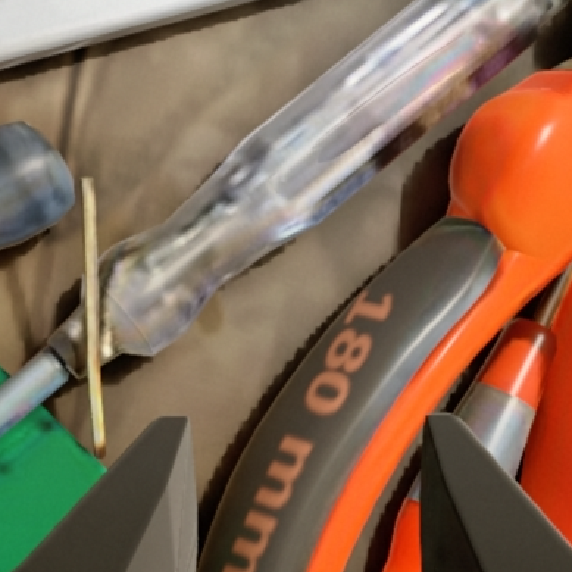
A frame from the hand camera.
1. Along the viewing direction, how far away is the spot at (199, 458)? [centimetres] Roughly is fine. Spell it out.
Nineteen centimetres.
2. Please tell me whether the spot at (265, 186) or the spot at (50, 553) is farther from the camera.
The spot at (265, 186).
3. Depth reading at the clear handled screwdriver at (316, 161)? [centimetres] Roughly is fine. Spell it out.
Seventeen centimetres.
